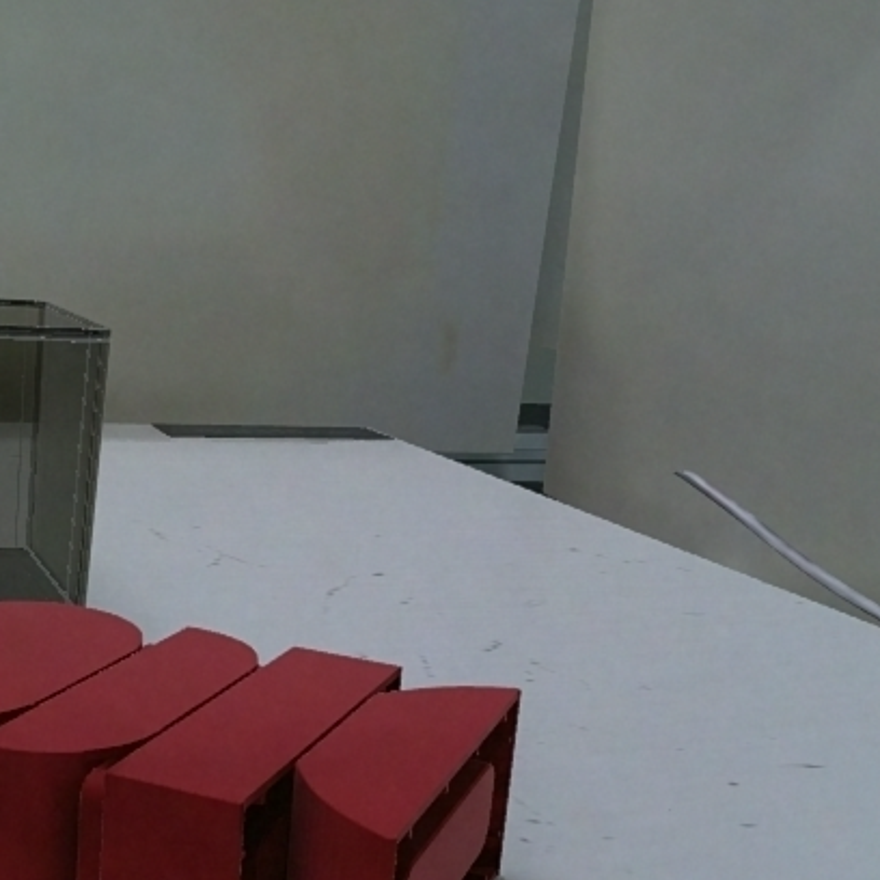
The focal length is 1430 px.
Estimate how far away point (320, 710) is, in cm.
20.7
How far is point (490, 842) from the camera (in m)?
0.230
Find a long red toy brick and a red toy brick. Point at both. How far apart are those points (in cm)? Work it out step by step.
Long red toy brick: at (143, 863), depth ≈ 18.0 cm
Red toy brick: at (42, 758), depth ≈ 18.4 cm
Difference in the image plane ≈ 1.9 cm
Depth difference = 18.4 - 18.0 = 0.4 cm
Distance = sqrt(difference in the image plane^2 + depth difference^2) = sqrt(1.9^2 + 0.4^2) = 1.9 cm
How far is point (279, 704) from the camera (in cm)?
20.9
